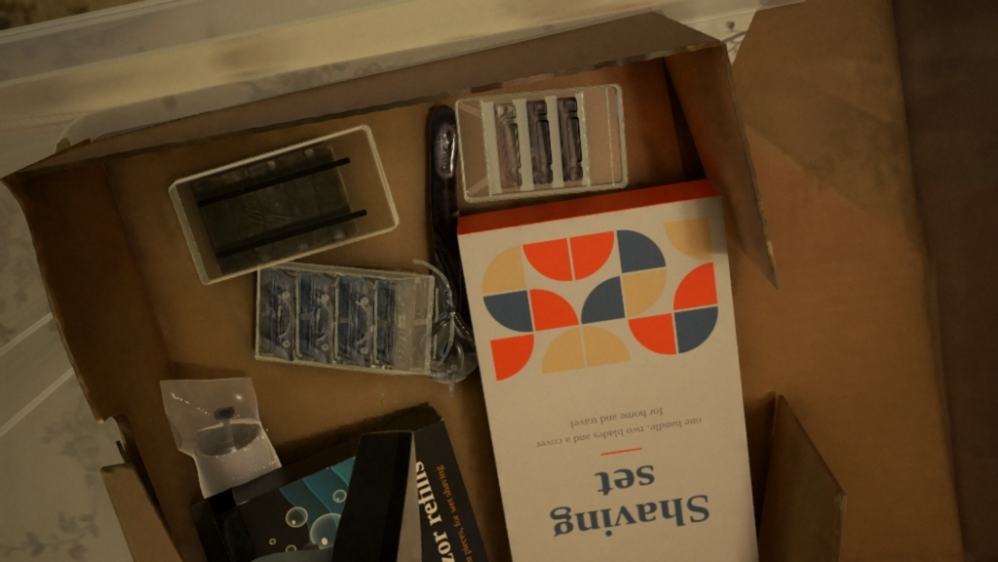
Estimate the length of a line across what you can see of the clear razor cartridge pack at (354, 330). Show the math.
True size ≈ 4.6 cm
Edges: (354, 265), (354, 370)
Size in pixels = 370 - 265 = 105 px
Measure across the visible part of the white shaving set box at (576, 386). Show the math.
True size ≈ 11.0 cm
Edges: (484, 396), (739, 369)
Size in pixels = sqrt((739 - 484)^2 + (396 - 369)^2) = 256 px
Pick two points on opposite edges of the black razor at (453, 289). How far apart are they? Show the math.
True size ≈ 12.4 cm
Edges: (452, 395), (455, 115)
Size in pixels = sqrt((455 - 452)^2 + (395 - 115)^2) = 280 px
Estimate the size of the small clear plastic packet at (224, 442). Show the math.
True size ≈ 4.9 cm
Edges: (202, 379), (239, 485)
Size in pixels = sqrt((239 - 202)^2 + (485 - 379)^2) = 112 px
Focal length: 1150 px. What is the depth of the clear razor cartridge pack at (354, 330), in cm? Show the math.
Depth = focal length * true size / size in pixels = 1150 * 4.6 / 105 = 50.4 cm
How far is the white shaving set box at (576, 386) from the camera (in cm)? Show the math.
Depth = focal length * true size / size in pixels = 1150 * 11.0 / 256 = 49.4 cm
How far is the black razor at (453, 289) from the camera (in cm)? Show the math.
Depth = focal length * true size / size in pixels = 1150 * 12.4 / 280 = 50.9 cm
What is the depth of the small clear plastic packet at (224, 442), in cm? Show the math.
Depth = focal length * true size / size in pixels = 1150 * 4.9 / 112 = 50.3 cm
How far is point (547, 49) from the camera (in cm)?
45.7
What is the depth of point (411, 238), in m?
0.520
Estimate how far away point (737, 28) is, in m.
0.501
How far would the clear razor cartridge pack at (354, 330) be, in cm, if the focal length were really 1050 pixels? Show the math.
Depth = focal length * true size / size in pixels = 1050 * 4.6 / 105 = 46.0 cm
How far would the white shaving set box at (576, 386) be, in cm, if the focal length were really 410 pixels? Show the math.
Depth = focal length * true size / size in pixels = 410 * 11.0 / 256 = 17.6 cm
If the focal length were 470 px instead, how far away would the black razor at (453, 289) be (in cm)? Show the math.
Depth = focal length * true size / size in pixels = 470 * 12.4 / 280 = 20.8 cm
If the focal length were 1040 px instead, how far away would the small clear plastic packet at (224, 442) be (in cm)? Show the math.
Depth = focal length * true size / size in pixels = 1040 * 4.9 / 112 = 45.5 cm
